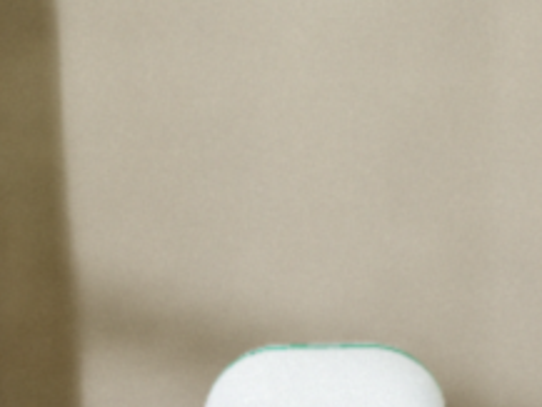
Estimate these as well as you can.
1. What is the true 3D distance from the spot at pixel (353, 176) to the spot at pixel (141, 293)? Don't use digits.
Sixty millimetres
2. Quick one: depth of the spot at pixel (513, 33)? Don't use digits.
Two hundred eighteen millimetres
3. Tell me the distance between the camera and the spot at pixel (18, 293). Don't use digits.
Two hundred thirty-two millimetres
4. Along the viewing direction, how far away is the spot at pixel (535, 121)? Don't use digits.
Two hundred twenty millimetres
